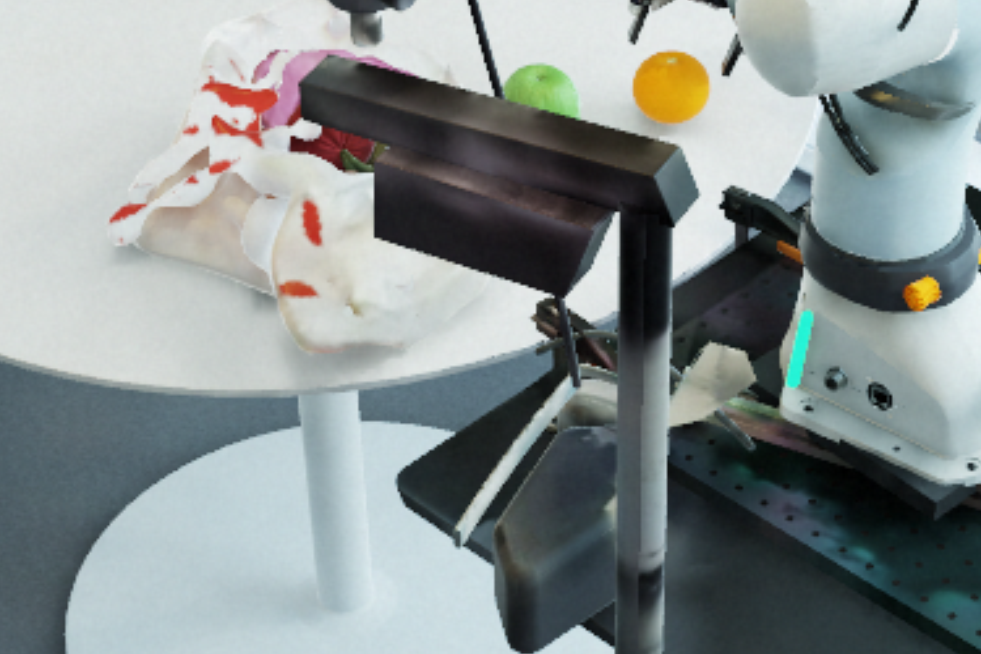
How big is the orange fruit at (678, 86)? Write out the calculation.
True size ≈ 7.2 cm
Edge pixels: (633, 86), (710, 86)
Size in pixels = 710 − 633 = 77 px
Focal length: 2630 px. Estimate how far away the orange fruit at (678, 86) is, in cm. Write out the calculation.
Distance = focal length × true size / size in pixels = 2630 × 7.2 / 77 = 245.9 cm
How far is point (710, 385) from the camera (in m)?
1.880
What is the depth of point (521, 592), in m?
1.797
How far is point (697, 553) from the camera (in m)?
1.920
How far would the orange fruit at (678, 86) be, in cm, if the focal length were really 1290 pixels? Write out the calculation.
Distance = focal length × true size / size in pixels = 1290 × 7.2 / 77 = 120.6 cm
